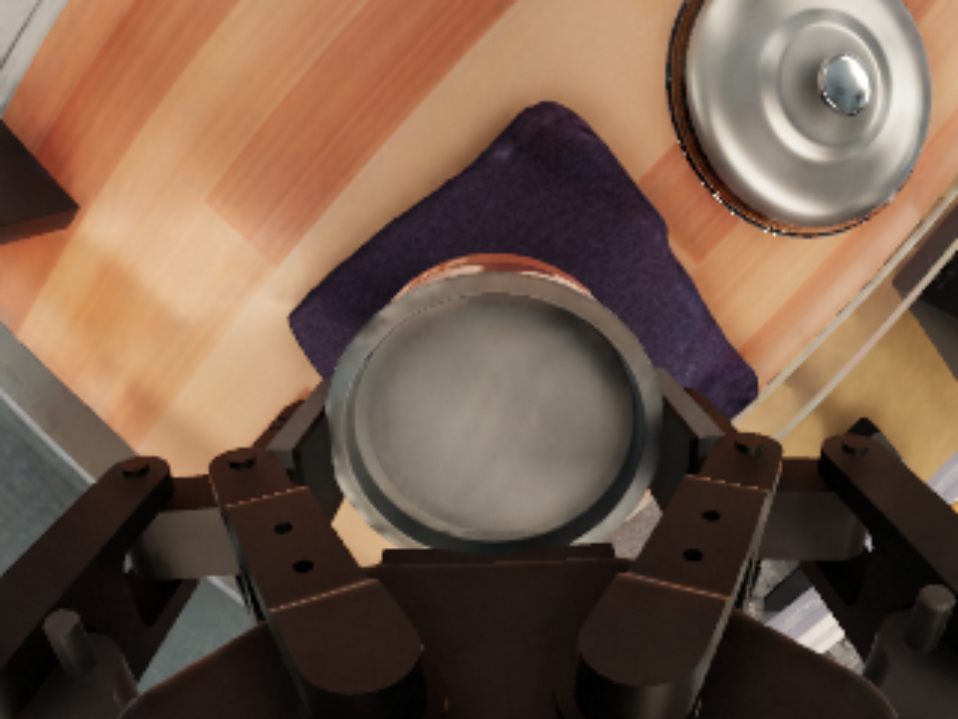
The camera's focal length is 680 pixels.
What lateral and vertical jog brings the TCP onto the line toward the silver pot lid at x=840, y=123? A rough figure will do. 10 centimetres right, then 7 centimetres up
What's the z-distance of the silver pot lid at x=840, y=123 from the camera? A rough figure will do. approx. 16 centimetres
